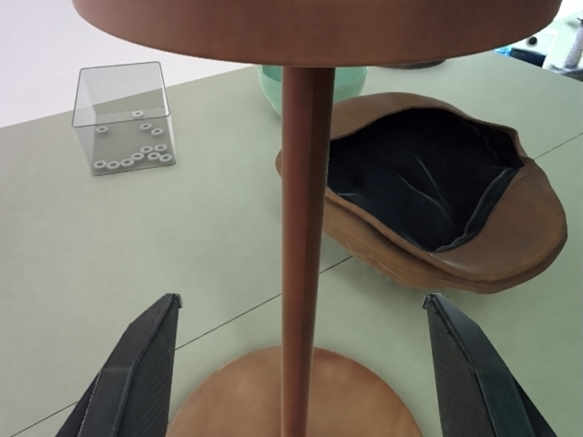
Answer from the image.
the clear plastic box near (124,92) width estimate (cm): 10
nearer the camera, the clear plastic box near (124,92) or the brown cap: brown cap
